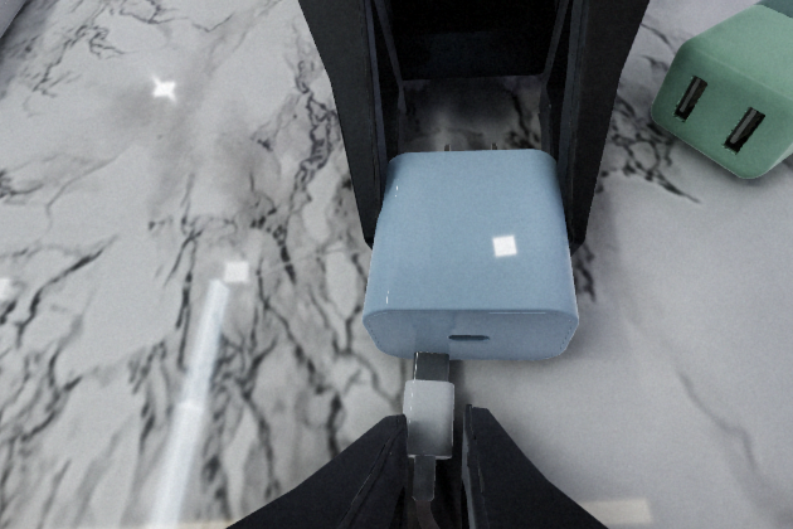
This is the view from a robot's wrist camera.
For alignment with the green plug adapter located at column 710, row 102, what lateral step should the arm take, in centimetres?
8 to the right
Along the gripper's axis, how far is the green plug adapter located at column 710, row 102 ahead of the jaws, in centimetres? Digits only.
6
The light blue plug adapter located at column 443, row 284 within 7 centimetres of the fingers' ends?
Yes.
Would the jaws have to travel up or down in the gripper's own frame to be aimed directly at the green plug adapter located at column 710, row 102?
up
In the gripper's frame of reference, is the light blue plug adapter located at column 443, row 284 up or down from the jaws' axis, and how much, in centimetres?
3 up
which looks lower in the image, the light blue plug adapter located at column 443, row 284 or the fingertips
The fingertips.
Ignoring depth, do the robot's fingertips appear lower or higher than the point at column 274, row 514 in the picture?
Higher.
